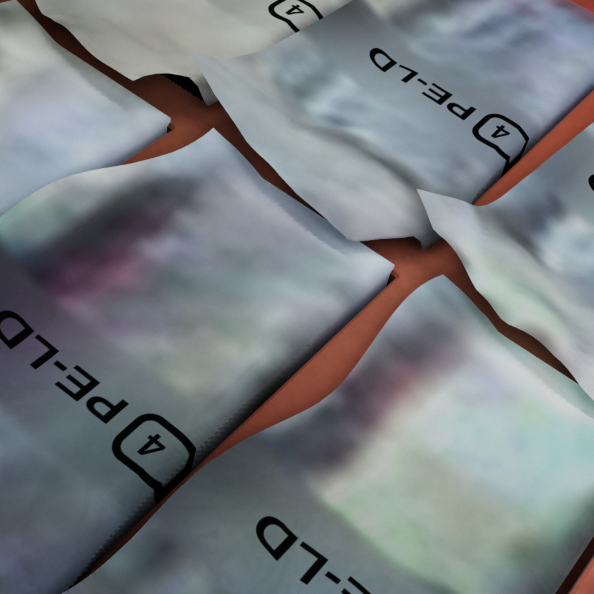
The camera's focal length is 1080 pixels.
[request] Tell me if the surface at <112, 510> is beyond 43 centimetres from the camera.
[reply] no
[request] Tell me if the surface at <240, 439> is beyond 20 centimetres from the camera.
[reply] yes
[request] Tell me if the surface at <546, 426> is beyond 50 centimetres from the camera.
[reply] no
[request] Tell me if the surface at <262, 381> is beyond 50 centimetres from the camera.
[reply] no
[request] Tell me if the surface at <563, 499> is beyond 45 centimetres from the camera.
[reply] no
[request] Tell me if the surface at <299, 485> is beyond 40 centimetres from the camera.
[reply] no
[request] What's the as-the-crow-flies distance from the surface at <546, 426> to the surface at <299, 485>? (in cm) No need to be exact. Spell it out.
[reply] six centimetres
